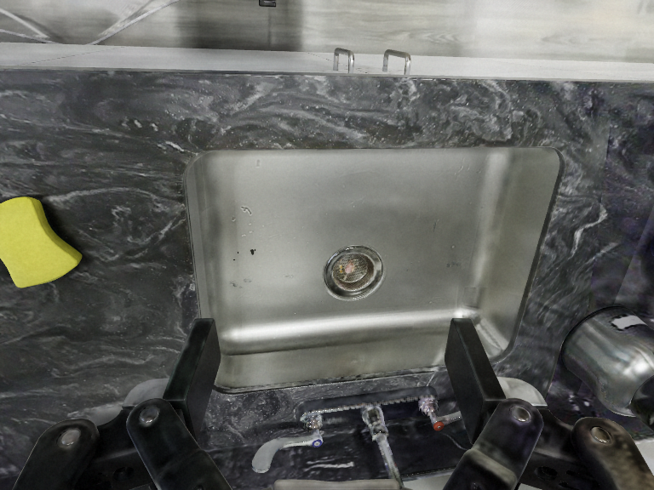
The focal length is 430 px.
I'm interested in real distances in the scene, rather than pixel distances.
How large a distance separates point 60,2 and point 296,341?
1075 mm

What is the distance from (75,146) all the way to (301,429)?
0.560m

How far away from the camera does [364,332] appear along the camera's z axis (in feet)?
2.729

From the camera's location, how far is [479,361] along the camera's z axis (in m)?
0.135

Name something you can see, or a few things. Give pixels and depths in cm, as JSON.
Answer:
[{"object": "yellow sponge", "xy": [23, 259], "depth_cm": 48.9}, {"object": "sink strainer", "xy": [369, 269], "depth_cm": 81.3}, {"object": "tap lever handle", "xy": [261, 466], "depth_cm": 61.7}]

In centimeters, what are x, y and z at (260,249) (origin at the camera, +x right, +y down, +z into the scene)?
(-11.4, 0.8, 73.1)

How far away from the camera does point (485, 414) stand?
125 mm

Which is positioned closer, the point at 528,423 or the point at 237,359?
the point at 528,423

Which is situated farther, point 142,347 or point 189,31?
point 189,31

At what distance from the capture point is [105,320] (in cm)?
57.8

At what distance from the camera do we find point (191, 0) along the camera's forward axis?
1.161m

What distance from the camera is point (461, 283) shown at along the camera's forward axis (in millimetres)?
846

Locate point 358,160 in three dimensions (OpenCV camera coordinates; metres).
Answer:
(0.050, -0.137, 0.691)

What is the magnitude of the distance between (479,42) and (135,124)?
4.045ft

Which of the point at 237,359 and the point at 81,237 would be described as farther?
the point at 237,359

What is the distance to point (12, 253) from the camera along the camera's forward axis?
48.2 centimetres

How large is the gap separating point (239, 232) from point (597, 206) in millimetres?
560

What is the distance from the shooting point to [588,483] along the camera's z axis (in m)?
0.111
